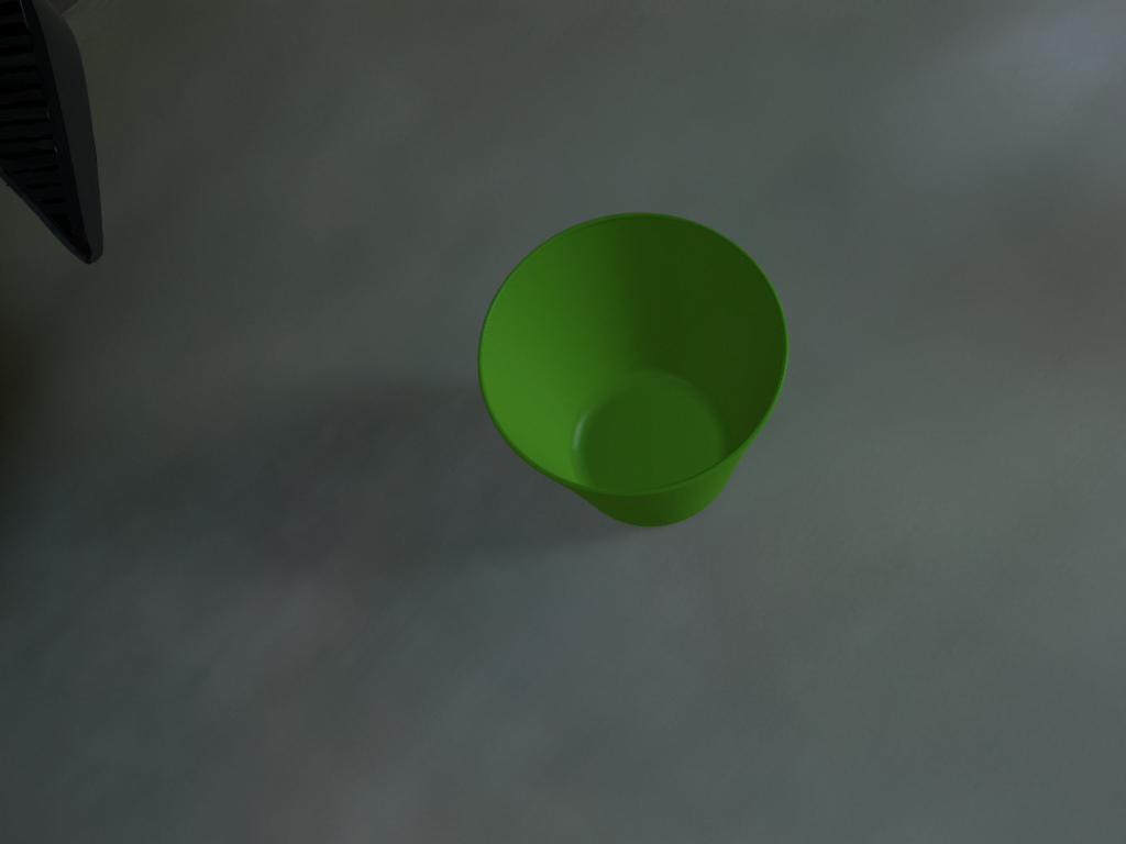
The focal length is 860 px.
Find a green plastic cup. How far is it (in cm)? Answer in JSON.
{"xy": [631, 365], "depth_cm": 30.0}
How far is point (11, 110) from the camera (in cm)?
16.9
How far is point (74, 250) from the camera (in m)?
0.180
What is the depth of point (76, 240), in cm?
17.9
